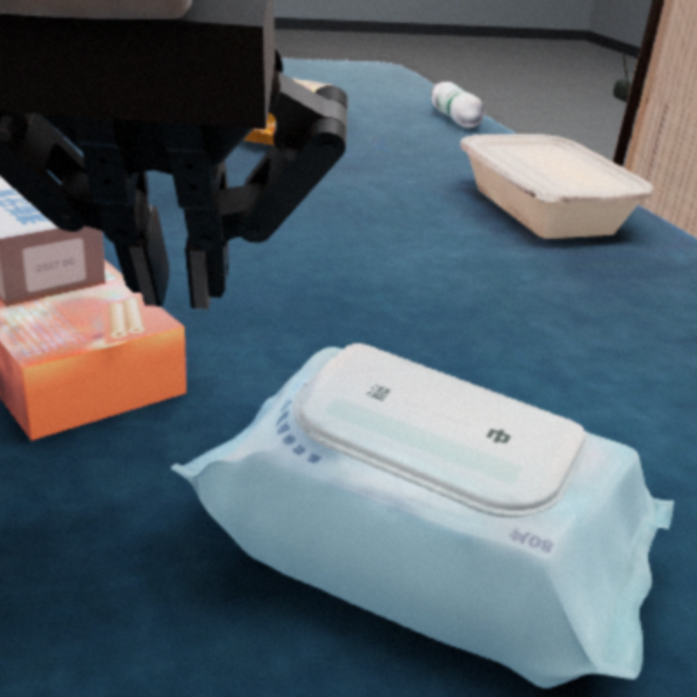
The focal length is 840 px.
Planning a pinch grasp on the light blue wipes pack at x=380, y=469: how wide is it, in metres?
0.103
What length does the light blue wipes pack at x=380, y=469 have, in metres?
0.175
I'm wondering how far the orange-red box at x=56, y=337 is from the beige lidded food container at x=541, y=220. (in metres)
0.447
